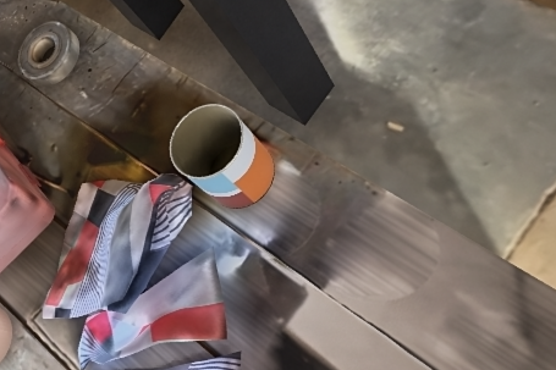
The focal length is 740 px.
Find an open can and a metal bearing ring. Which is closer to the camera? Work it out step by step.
Open can: at (196, 154), depth ≈ 104.1 cm
Metal bearing ring: at (53, 73), depth ≈ 124.7 cm
Compare the depths: 104.1 < 124.7
Closer to the camera: open can
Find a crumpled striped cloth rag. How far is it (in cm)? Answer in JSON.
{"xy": [106, 235], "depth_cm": 109.4}
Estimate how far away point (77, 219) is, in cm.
116.3
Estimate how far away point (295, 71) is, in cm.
185.1
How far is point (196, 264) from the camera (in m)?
1.014
